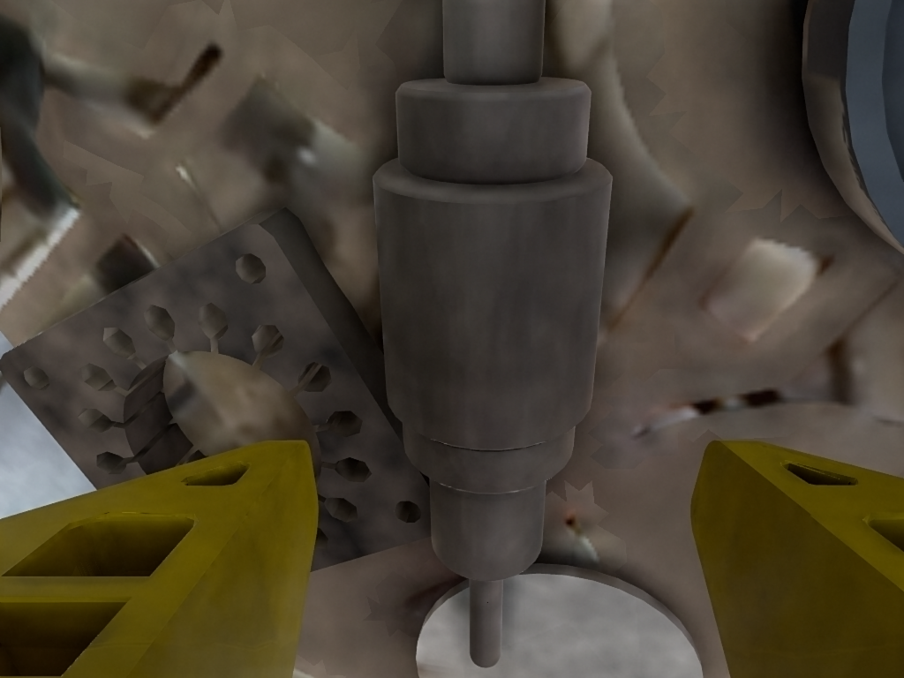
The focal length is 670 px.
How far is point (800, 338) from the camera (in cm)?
11.7
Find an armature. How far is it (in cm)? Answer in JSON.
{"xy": [468, 144], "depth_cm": 8.5}
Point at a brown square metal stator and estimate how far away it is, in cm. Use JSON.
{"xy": [258, 278], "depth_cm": 11.6}
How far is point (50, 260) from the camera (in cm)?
13.6
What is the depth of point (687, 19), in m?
0.10
